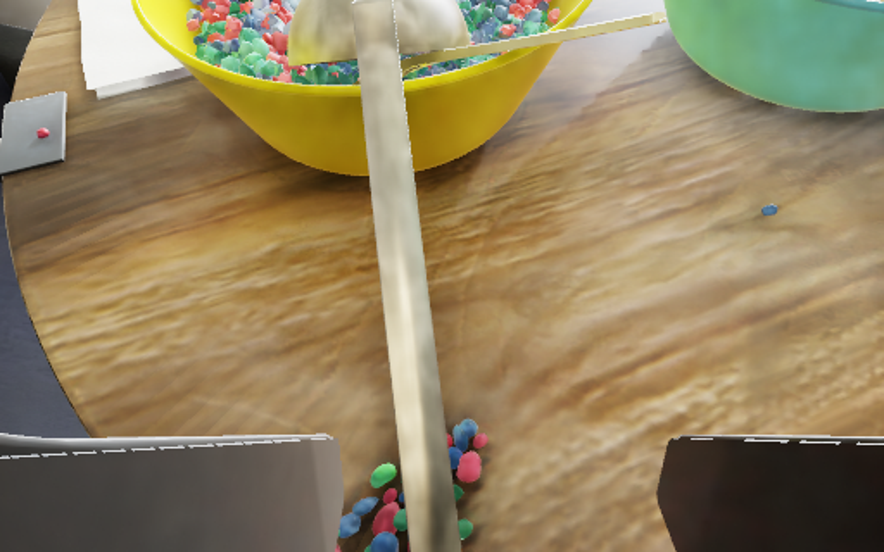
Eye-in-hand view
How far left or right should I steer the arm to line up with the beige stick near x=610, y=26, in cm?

right by 3.5 centimetres

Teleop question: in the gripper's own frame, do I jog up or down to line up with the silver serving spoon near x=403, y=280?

down

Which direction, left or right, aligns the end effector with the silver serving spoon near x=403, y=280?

left

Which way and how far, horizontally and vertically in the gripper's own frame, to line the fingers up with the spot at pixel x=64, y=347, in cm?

left by 13.5 centimetres; down by 5.8 centimetres

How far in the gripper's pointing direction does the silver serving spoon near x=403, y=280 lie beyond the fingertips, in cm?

around 8.4 centimetres

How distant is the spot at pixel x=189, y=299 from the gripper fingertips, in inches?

around 6.7 inches

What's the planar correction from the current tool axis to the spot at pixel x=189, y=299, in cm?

left by 9.8 centimetres; down by 4.9 centimetres

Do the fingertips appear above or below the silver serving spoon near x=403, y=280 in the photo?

below

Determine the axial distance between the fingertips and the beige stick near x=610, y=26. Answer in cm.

around 10.8 centimetres

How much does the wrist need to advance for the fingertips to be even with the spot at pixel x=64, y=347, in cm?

around 11.2 centimetres

